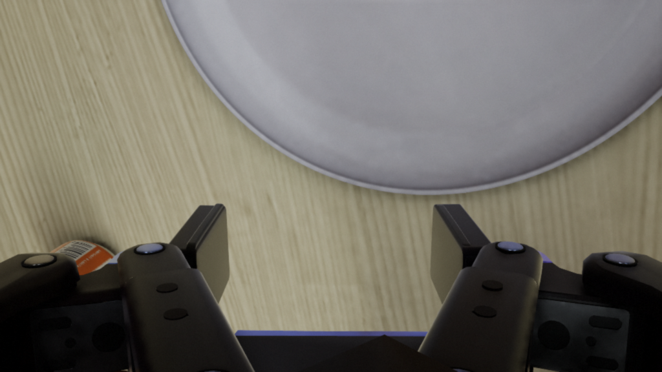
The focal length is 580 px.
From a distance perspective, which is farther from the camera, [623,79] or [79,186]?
[79,186]

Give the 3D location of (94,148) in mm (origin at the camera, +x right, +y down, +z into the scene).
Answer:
(-145, -23, 353)

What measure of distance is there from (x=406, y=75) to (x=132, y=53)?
155 millimetres

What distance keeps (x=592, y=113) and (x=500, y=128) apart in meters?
0.04

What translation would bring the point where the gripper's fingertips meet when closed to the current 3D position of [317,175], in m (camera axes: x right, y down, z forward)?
(-0.008, -0.019, 0.157)

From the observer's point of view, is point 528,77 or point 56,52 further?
point 56,52

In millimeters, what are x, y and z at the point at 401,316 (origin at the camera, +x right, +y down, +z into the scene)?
(41, 76, 335)

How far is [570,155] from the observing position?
25.9 centimetres

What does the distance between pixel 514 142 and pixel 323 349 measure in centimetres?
21.9

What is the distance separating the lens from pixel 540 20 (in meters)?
0.26

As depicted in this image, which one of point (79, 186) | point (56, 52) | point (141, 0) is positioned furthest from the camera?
point (79, 186)

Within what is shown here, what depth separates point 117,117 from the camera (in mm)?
341

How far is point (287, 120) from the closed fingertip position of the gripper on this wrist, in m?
0.15

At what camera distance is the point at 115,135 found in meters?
0.35

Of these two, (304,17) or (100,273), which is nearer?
(100,273)

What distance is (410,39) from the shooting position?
0.27m

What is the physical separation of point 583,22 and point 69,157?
0.985 feet

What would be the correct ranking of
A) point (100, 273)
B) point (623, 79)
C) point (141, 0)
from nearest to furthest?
1. point (100, 273)
2. point (623, 79)
3. point (141, 0)

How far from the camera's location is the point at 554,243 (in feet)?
0.97

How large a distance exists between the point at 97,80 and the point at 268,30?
0.373ft

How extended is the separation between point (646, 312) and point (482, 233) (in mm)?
40

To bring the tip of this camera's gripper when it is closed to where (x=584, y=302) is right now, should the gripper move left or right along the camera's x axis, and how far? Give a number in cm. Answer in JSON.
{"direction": "right", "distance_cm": 4.5}

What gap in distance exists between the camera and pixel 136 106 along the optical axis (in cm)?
33.5

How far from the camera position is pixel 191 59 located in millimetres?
295

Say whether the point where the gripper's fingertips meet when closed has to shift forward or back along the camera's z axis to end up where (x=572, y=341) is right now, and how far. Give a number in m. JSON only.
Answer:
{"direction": "back", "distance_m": 0.056}

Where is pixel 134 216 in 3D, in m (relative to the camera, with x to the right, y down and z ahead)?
(-0.124, 0.019, 0.364)

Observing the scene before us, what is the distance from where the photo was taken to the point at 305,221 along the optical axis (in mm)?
330
